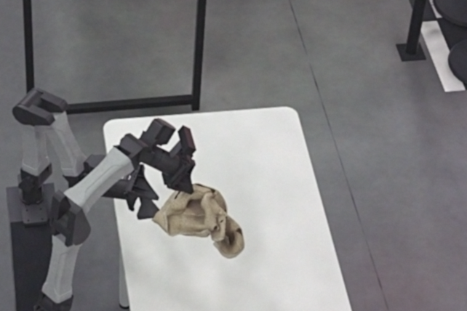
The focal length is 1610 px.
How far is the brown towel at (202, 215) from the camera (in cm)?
444.2
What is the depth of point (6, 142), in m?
5.95
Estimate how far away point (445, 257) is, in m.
5.63
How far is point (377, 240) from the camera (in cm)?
567.8
